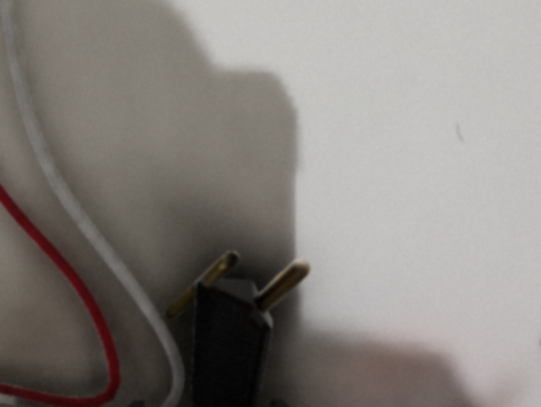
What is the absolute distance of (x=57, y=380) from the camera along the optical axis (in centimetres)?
10.7

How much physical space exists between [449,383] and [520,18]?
13.2 centimetres

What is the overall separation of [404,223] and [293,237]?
34 mm

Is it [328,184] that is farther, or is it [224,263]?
[328,184]

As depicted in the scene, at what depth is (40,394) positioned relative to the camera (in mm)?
93

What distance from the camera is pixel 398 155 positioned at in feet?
0.38

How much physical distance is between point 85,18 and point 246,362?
102 mm

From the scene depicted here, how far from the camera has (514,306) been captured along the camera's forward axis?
13.0 centimetres

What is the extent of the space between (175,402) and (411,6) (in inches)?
5.47

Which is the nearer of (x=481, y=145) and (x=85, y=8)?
(x=85, y=8)

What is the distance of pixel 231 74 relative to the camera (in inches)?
4.24

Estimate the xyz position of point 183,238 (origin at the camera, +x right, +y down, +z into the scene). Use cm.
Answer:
(-2.4, 0.9, 11.0)

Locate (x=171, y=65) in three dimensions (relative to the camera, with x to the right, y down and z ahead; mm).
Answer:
(-26, -38, 105)

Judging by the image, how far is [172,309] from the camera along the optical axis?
10.7 cm

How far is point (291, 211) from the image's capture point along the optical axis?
0.373ft

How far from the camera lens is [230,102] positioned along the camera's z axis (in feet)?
0.35
